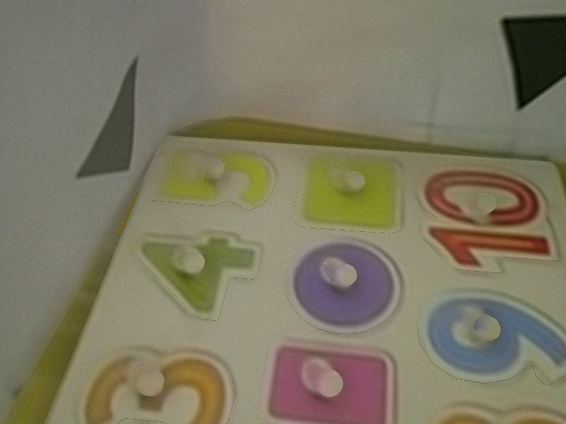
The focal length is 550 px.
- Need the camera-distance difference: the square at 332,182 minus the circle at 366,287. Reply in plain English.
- The square at 332,182 sits 4.2 cm further back.
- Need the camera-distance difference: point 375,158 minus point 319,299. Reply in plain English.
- Point 375,158 sits 5.5 cm further back.
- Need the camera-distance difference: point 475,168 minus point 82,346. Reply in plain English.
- Point 475,168 sits 5.5 cm further back.
